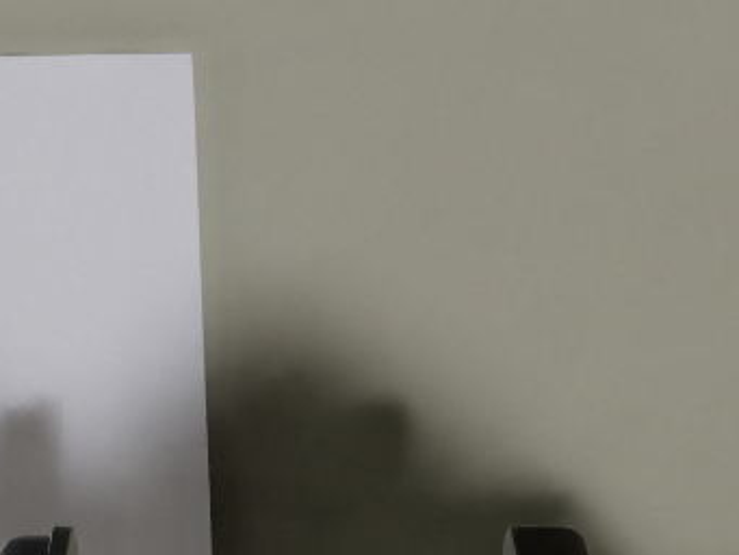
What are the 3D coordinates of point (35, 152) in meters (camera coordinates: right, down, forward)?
(-0.037, -0.014, 0.173)

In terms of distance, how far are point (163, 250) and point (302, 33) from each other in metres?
0.030

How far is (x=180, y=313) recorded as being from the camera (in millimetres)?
182

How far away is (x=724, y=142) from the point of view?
0.582ft

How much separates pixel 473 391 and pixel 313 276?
0.025 m

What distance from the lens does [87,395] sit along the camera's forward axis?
0.611ft

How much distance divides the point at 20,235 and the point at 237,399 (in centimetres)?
3.3

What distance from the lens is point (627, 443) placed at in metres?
0.196

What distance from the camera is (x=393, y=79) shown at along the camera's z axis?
173mm

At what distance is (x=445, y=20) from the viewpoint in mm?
170

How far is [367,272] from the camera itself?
0.183 meters

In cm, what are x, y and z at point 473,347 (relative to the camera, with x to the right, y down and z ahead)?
(1.2, 0.8, 18.9)

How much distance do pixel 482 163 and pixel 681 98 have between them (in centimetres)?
2.3

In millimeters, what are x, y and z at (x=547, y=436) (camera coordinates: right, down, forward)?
(21, 19, 195)

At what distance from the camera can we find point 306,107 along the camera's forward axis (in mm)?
174

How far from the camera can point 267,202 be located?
0.586 feet

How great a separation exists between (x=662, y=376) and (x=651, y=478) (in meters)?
0.015
